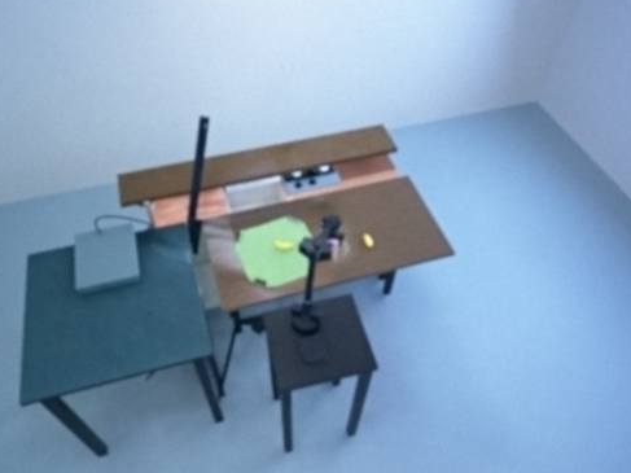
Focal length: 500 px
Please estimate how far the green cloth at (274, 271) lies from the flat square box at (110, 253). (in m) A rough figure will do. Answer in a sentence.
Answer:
The direct distance between the green cloth at (274, 271) and the flat square box at (110, 253) works out to 0.6 m.
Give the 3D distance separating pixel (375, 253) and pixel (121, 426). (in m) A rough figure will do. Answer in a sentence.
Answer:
The distance from pixel (375, 253) to pixel (121, 426) is 1.4 m.
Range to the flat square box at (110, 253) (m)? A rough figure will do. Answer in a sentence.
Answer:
Looking through the camera, the flat square box at (110, 253) is about 1.9 m away.
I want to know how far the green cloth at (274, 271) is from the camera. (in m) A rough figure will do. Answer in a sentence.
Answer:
Relative to the camera, the green cloth at (274, 271) sits at a depth of 1.9 m.
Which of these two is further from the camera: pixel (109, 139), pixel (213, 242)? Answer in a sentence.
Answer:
Comparing how far pixel (109, 139) and pixel (213, 242) are from the camera, the farther is pixel (109, 139).
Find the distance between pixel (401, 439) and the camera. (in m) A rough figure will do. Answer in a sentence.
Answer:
Pixel (401, 439) sits 2.3 m from the camera.
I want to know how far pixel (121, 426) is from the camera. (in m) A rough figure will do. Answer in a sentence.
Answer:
From the viewpoint of this photo, pixel (121, 426) is 2.3 m away.
